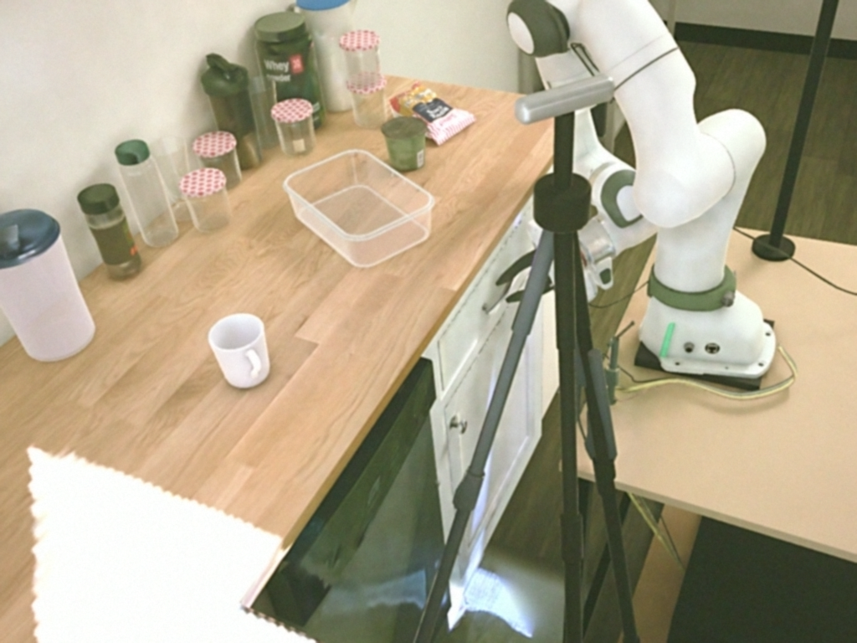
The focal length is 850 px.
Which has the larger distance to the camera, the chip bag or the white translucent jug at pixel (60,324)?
chip bag

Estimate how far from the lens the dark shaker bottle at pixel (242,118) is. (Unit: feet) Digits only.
5.6

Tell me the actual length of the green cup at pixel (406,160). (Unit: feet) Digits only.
0.4

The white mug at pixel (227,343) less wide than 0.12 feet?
nope

